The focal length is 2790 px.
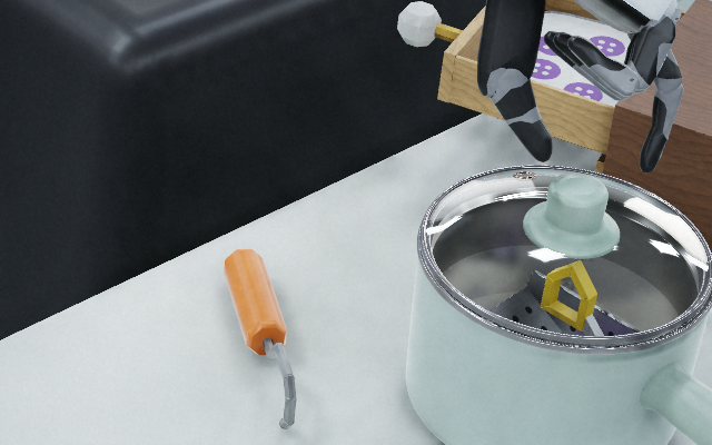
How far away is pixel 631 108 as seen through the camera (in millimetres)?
1611

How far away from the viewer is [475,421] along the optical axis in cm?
144.2

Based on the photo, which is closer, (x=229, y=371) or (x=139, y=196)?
(x=229, y=371)

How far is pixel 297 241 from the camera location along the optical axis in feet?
5.295

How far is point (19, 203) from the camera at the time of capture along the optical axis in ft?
6.255

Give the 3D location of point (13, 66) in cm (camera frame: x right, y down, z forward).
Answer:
(-22.7, -10.4, 185.4)

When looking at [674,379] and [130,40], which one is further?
[130,40]

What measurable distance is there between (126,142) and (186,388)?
34.8cm

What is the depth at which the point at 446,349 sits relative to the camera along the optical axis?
56.50 inches

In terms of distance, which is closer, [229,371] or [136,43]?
[229,371]

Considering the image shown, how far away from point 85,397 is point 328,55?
0.486 m

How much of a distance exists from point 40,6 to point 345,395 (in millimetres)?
442

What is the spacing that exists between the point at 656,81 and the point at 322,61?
20.10 inches

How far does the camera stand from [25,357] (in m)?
1.500

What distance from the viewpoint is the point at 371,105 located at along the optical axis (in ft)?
6.440

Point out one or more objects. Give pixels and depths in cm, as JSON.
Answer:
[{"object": "hook", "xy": [259, 294], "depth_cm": 152.7}, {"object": "clear glass pot lid", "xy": [591, 226], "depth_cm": 143.2}]

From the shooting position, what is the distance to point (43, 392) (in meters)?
1.478

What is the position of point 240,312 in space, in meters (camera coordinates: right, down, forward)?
(-0.063, 0.049, 1.523)
